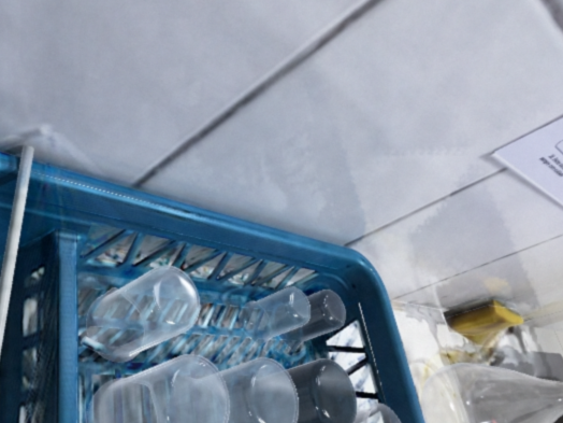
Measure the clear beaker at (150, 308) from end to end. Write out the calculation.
Physical span ≈ 6.9 cm
Opposite edges: (92, 338), (195, 286)
Span in the image = sqrt((195 - 92)^2 + (338 - 286)^2) = 115 px
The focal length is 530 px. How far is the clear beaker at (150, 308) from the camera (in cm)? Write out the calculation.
Distance = focal length * physical span / span in the image = 530 * 6.9 / 115 = 31.8 cm
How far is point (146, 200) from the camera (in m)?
0.294
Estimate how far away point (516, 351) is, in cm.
82.3
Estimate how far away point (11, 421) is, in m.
0.255
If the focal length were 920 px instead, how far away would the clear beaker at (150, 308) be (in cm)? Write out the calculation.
Distance = focal length * physical span / span in the image = 920 * 6.9 / 115 = 55.2 cm
